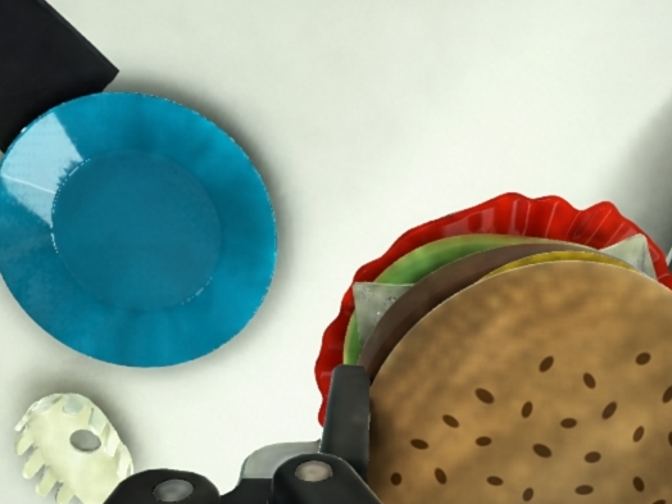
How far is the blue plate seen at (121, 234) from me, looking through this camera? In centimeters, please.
31.1 centimetres

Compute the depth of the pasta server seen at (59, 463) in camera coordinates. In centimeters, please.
33.6 centimetres

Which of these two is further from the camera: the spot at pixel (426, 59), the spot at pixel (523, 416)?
the spot at pixel (426, 59)

